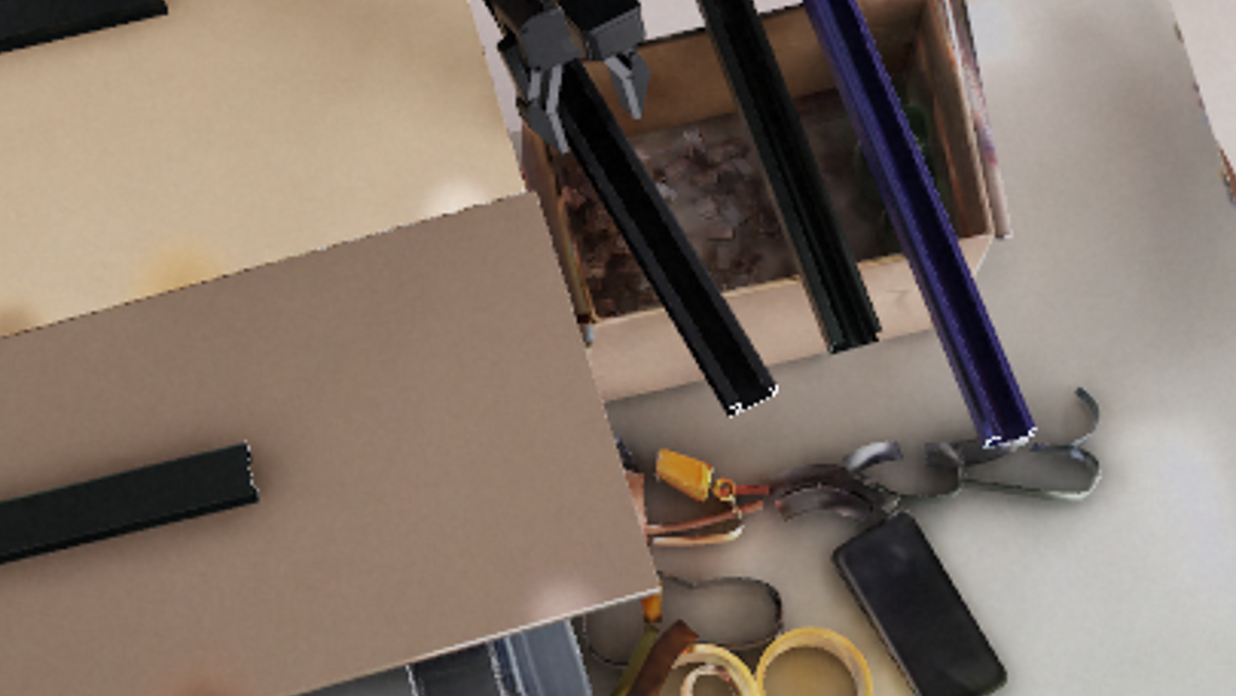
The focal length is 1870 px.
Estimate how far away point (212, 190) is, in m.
1.406
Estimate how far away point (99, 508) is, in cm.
128.5
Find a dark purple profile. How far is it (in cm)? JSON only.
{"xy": [904, 187], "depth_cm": 140.8}
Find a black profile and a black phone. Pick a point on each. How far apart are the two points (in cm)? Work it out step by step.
Black profile: at (590, 117), depth ≈ 145.5 cm
Black phone: at (929, 660), depth ≈ 143.6 cm
Difference in the image plane ≈ 49.2 cm
Depth difference = 145.5 - 143.6 = 1.9 cm
Straight-line distance = sqrt(difference in the image plane^2 + depth difference^2) = sqrt(49.2^2 + 1.9^2) = 49.2 cm
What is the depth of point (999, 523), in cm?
148.5
